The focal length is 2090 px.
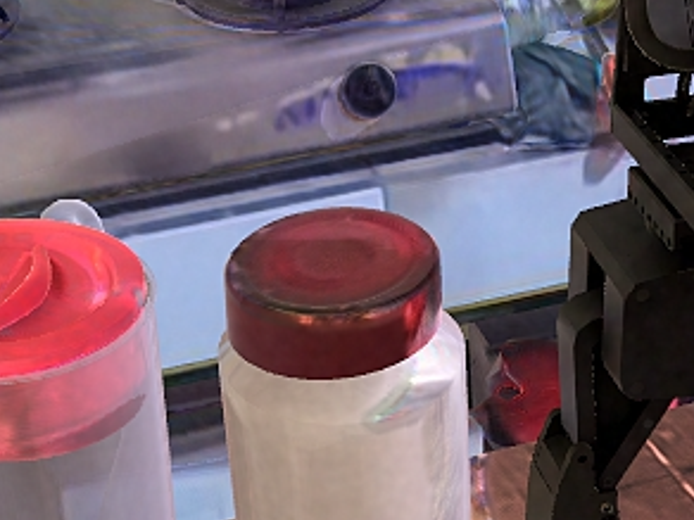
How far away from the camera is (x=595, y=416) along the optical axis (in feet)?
2.343

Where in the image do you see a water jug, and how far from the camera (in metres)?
(77,445), 0.917 metres

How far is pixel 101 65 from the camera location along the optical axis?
6.012 ft

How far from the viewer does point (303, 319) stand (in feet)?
3.214

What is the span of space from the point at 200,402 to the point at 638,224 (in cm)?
151.3

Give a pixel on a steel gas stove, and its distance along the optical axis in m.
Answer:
[131, 96], 1.821 m

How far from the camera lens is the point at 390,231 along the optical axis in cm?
104.6

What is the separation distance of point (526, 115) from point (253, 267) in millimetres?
926

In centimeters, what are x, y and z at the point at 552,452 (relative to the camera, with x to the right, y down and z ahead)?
(7.1, 6.7, 72.5)

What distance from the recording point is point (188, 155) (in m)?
1.829

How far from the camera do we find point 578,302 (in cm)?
70.1

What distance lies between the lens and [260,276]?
1.014 m

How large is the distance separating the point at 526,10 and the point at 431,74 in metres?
0.173

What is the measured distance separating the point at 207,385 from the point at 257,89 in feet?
1.545

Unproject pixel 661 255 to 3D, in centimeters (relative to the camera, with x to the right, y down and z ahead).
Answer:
(10.2, -0.2, 67.8)

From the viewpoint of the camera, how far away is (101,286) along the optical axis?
95.0 centimetres
